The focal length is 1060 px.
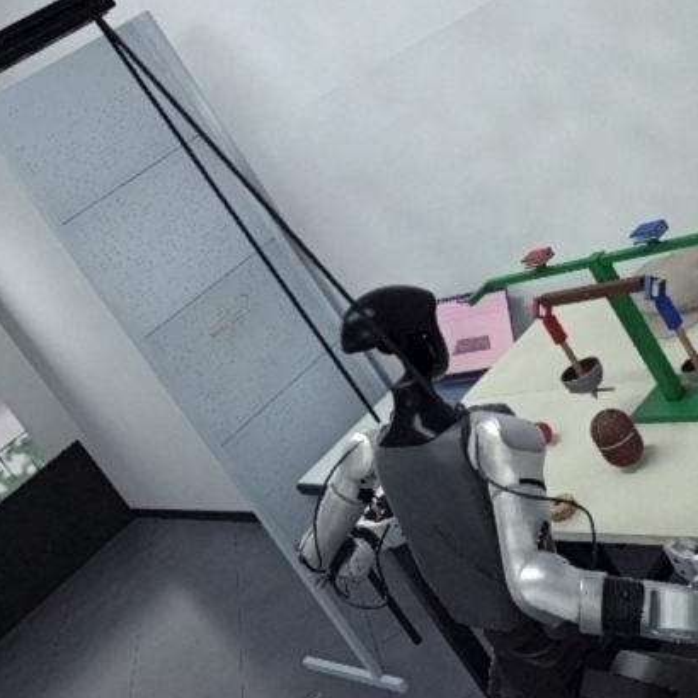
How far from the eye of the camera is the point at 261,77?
288.7 cm

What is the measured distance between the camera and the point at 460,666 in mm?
2927

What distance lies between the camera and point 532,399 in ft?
7.062

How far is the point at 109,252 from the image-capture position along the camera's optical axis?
107.38 inches

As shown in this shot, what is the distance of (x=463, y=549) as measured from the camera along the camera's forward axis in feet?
4.604

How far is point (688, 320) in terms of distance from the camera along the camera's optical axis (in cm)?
202.0

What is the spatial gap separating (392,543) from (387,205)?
4.098 feet

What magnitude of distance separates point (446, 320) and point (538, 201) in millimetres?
526

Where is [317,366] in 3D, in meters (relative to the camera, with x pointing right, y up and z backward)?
(-0.089, -0.049, -3.039)

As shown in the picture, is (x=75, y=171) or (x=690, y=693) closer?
(x=690, y=693)

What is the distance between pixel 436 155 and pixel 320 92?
38.1 cm

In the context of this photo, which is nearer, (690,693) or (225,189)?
(690,693)

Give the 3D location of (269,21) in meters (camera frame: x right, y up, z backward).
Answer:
(-0.205, 0.850, -2.715)

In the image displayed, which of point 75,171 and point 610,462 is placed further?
point 75,171

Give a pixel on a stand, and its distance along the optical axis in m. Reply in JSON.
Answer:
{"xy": [661, 399], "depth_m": 1.800}

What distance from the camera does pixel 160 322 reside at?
278.6 cm

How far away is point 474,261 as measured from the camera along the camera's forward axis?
9.042ft

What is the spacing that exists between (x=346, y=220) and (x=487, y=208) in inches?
22.06
